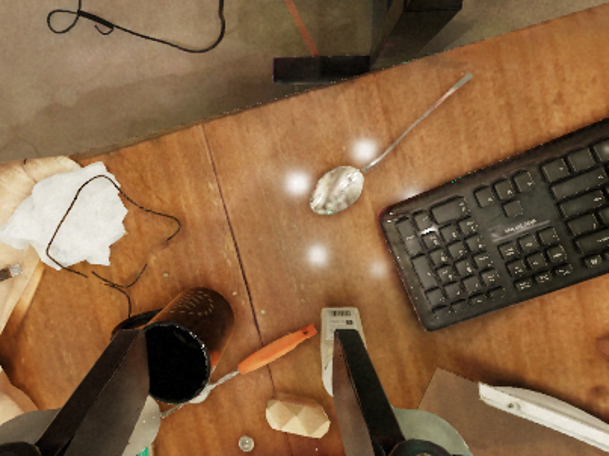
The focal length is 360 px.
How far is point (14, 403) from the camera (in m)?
0.464
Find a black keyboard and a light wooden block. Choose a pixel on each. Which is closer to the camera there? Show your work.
Black keyboard: at (488, 236), depth ≈ 36.4 cm
Light wooden block: at (281, 408), depth ≈ 40.3 cm
Comparison: 36.4 < 40.3
Closer to the camera: black keyboard
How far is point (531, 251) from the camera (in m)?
0.358
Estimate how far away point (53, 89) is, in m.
1.276
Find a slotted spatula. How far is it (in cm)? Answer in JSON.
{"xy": [263, 354], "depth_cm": 41.2}
